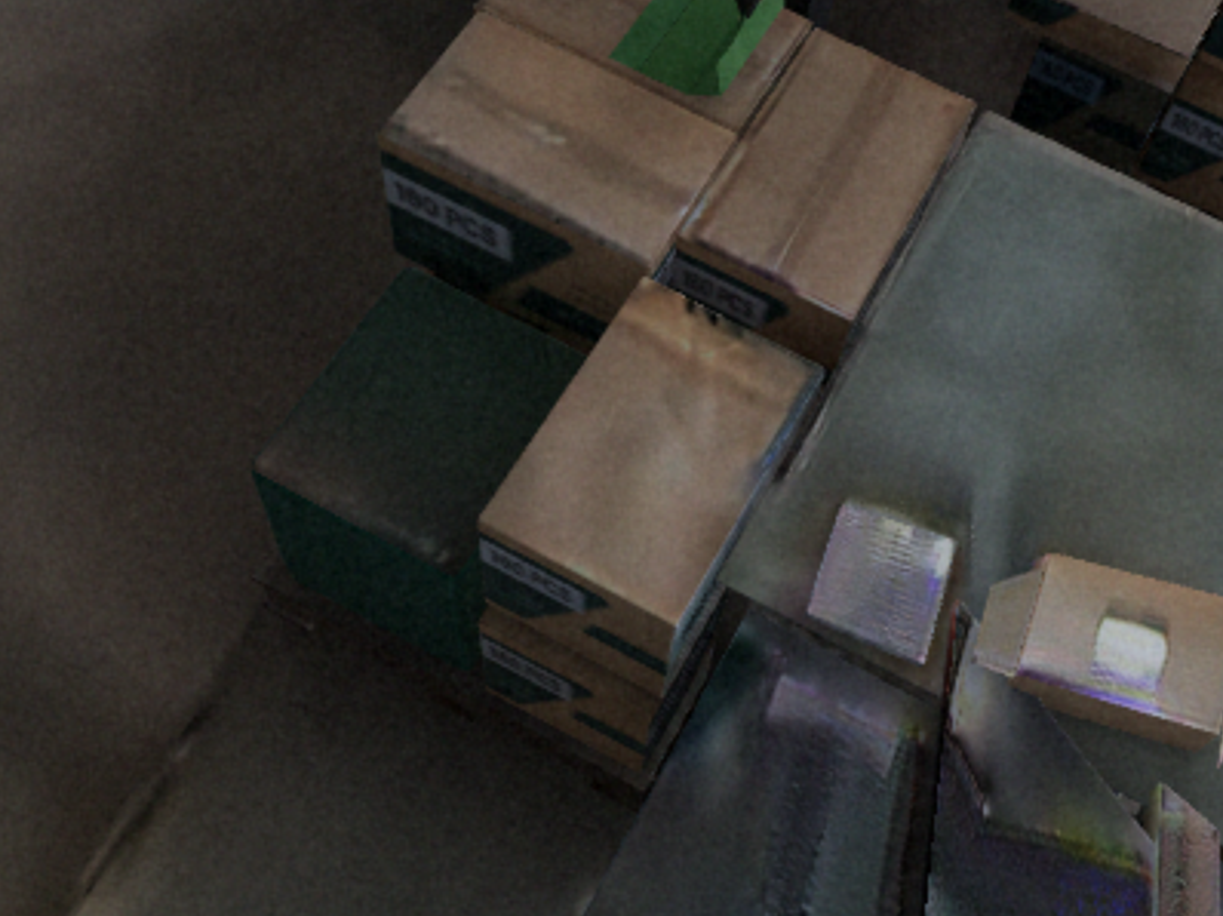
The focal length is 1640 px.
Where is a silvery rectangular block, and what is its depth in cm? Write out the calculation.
Position in the image: (880, 600)
Edges: (820, 564), (939, 604)
Size in pixels = √((939 - 820)² + (604 - 564)²) = 126 px
Real size ≈ 15.6 cm
Distance from the camera = focal length × real size / size in pixels = 1640 × 15.6 / 126 = 203.0 cm
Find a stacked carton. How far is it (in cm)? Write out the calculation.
Position in the image: (714, 419)
Edges: (555, 639), (728, 319)
Size in pixels = √((728 - 555)² + (639 - 319)²) = 364 px
Real size ≈ 49.5 cm
Distance from the camera = focal length × real size / size in pixels = 1640 × 49.5 / 364 = 223.0 cm
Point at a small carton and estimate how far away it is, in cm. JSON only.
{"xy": [1132, 650], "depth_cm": 199.7}
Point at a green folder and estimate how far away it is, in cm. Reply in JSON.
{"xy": [671, 32], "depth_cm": 247.6}
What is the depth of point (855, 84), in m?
2.480
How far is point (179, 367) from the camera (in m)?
2.912
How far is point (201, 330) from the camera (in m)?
2.953
